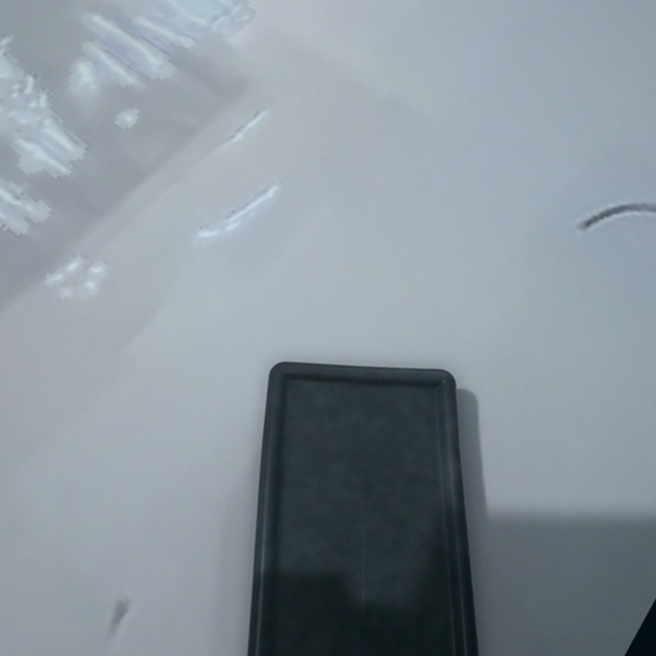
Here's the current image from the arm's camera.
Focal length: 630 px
**Work out how far the spot at pixel (416,321) is from the camera's viewpoint. (in cm)**
19.8 centimetres

**Work out how far the spot at pixel (472,26) is from the camera's viewpoint. (in cm)**
25.1 centimetres

**Work out how far the spot at pixel (22,421) is from the camera's viewpoint. (in cm)**
19.0 centimetres

**Work out how far the spot at pixel (172,604) is from the camera's viewpoint. (in cm)**
16.7 centimetres

